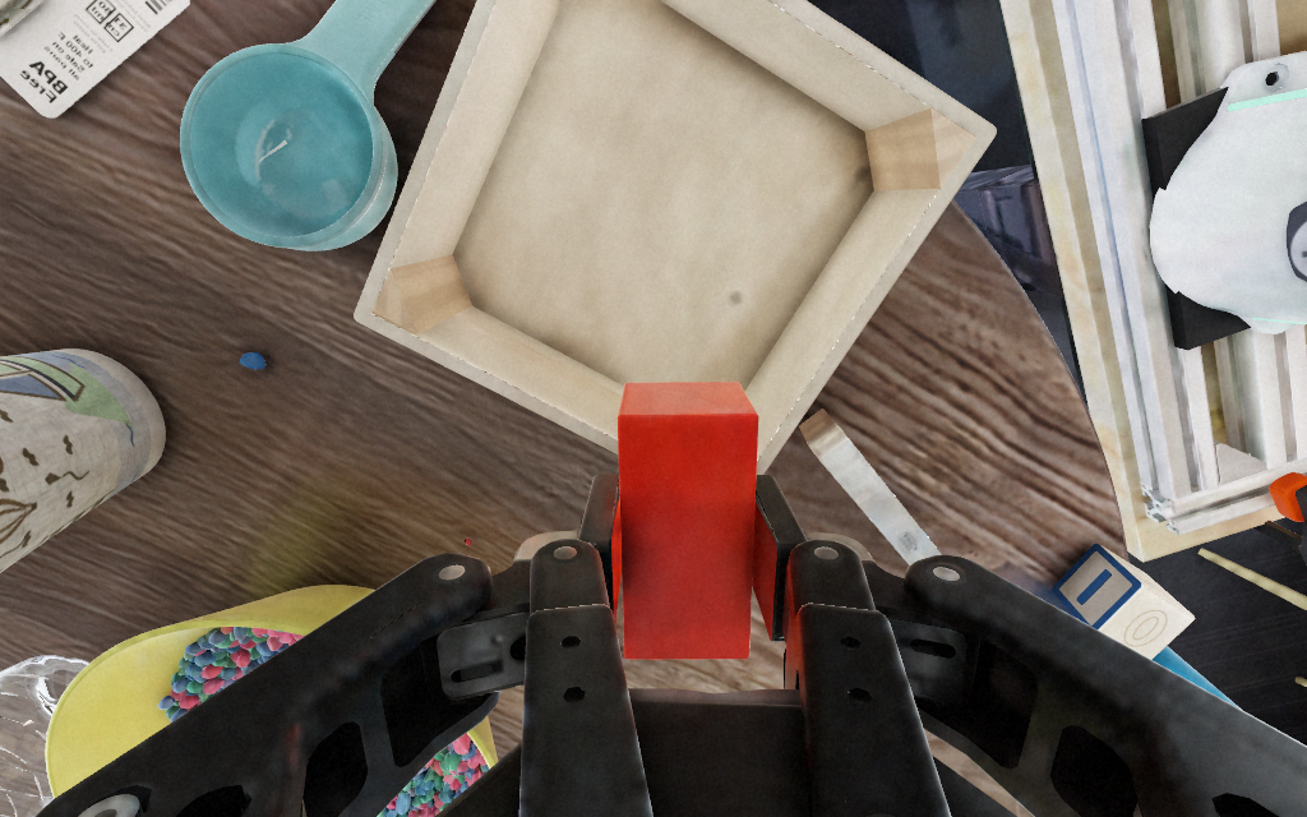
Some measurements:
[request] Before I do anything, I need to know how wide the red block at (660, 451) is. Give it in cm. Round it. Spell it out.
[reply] Three centimetres
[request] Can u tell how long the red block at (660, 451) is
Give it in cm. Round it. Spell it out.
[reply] Six centimetres
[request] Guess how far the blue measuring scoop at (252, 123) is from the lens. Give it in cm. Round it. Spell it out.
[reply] Twenty centimetres
